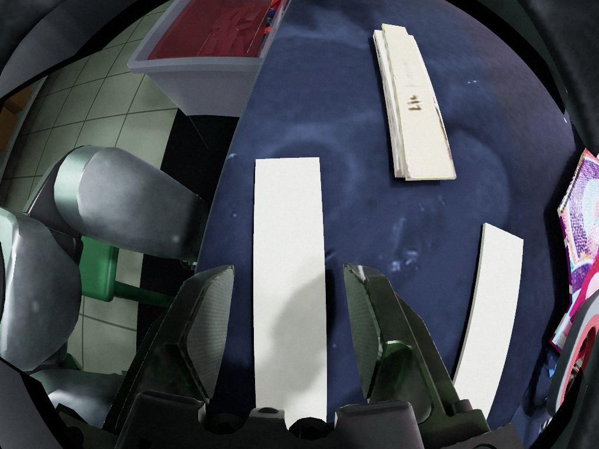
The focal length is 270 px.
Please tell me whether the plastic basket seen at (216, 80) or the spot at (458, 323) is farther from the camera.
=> The plastic basket seen at (216, 80).
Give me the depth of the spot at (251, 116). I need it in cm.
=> 14.0 centimetres.
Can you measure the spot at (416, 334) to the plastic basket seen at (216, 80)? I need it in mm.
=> 637 millimetres.
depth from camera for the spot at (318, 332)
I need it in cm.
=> 11.0 centimetres.
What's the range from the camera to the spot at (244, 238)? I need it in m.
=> 0.124 metres.
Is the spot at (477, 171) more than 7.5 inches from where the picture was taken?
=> No.
